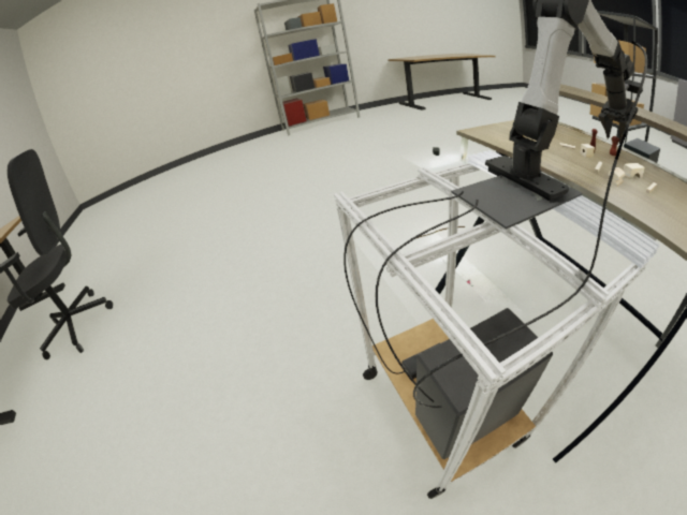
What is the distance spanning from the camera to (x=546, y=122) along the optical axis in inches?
19.40

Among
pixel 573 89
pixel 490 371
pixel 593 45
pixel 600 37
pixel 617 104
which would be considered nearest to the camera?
pixel 490 371

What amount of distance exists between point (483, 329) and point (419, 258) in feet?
0.87

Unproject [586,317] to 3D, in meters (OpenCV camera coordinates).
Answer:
(0.324, 0.079, 0.340)

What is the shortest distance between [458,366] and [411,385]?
34.0cm

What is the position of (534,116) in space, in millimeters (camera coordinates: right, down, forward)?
(367, -272, 505)

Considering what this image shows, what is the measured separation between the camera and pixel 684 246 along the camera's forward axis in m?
0.35

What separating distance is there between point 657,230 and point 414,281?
0.51 metres

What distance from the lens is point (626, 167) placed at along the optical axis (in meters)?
0.56

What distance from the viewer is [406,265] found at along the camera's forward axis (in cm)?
46.6

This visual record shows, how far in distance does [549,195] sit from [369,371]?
0.81 m

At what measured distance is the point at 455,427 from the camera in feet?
1.75

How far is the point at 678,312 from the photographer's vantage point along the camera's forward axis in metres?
0.58

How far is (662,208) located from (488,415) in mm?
601

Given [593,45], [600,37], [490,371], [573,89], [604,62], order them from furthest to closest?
[573,89] > [604,62] > [593,45] > [600,37] > [490,371]

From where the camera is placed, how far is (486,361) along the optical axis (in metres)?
0.32

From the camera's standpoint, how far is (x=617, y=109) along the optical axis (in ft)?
1.89

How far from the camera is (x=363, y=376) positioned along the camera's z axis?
1.08 metres

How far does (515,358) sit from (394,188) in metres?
0.47

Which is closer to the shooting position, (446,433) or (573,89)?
(446,433)

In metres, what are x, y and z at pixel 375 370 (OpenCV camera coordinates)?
(0.110, 0.392, 1.066)

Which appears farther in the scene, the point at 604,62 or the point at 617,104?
the point at 617,104

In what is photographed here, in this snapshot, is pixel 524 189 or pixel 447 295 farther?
pixel 447 295
